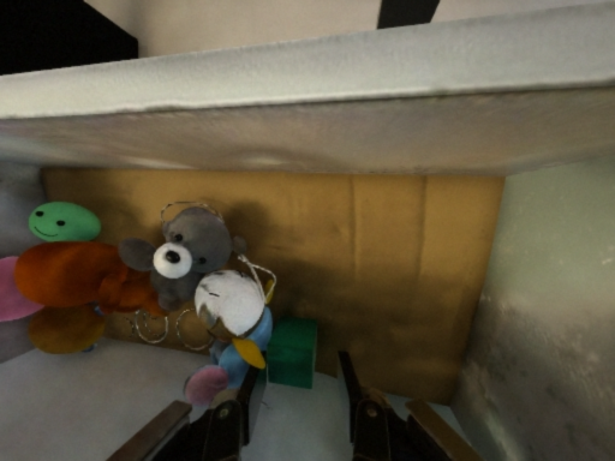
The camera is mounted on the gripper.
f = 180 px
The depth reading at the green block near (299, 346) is 11.5 cm.
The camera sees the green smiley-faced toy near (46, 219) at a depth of 11.9 cm.
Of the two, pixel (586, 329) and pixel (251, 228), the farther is pixel (251, 228).
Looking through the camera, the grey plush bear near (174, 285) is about 10.9 cm away.
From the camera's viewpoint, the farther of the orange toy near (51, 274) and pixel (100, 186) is pixel (100, 186).
